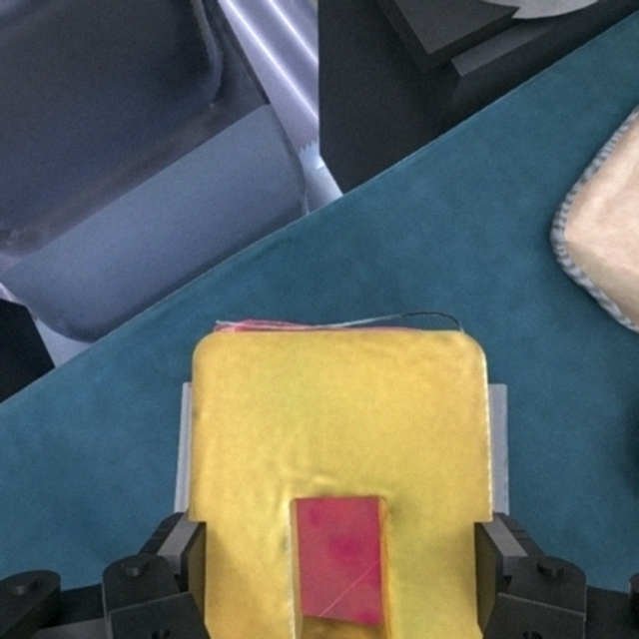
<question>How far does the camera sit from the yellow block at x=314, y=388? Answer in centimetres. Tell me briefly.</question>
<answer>The depth of the yellow block at x=314, y=388 is 13 centimetres.</answer>
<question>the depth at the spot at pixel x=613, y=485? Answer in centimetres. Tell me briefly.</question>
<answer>In this image, the depth of the spot at pixel x=613, y=485 is roughly 21 centimetres.</answer>
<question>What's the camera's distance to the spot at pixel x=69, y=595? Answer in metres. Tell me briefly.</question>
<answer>The camera is separated from the spot at pixel x=69, y=595 by 0.10 metres.</answer>
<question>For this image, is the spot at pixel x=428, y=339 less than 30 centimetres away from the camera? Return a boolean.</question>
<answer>true</answer>
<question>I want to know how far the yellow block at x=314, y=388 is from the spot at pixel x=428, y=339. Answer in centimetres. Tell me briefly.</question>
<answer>Going straight from the yellow block at x=314, y=388 to the spot at pixel x=428, y=339 covers 3 centimetres.</answer>
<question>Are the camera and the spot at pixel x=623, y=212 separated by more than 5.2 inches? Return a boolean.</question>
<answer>true</answer>
